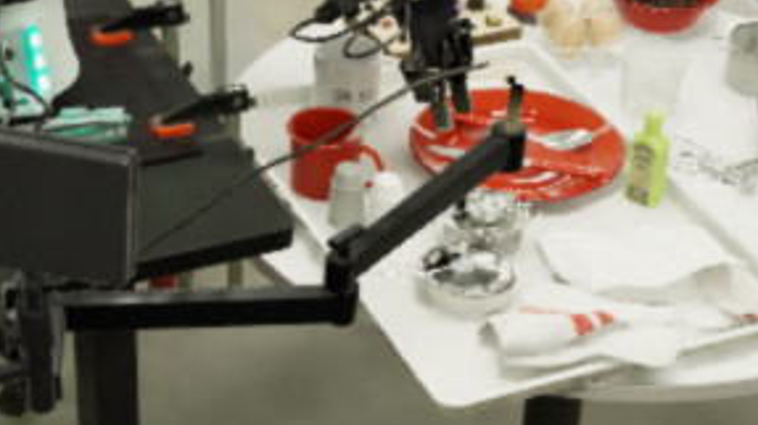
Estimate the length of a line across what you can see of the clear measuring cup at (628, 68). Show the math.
True span ≈ 11.9 cm
Endpoints: (591, 52), (678, 91)
Span in pixels = sqrt((678 - 591)^2 + (91 - 52)^2) = 95 px
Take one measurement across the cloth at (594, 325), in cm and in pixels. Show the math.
True span ≈ 22.0 cm
Endpoints: (483, 323), (691, 327)
Span in pixels = sqrt((691 - 483)^2 + (327 - 323)^2) = 208 px
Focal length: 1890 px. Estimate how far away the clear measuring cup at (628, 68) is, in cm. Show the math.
Distance from the camera = focal length * true span / span in pixels = 1890 * 11.9 / 95 = 236.7 cm
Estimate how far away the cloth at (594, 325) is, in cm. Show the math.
Distance from the camera = focal length * true span / span in pixels = 1890 * 22.0 / 208 = 199.9 cm
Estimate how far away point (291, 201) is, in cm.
211.4
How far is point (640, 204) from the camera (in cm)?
217.8
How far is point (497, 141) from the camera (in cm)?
152.6
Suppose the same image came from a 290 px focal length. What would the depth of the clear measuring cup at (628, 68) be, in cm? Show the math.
Distance from the camera = focal length * true span / span in pixels = 290 * 11.9 / 95 = 36.3 cm
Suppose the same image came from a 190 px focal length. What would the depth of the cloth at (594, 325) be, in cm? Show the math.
Distance from the camera = focal length * true span / span in pixels = 190 * 22.0 / 208 = 20.1 cm
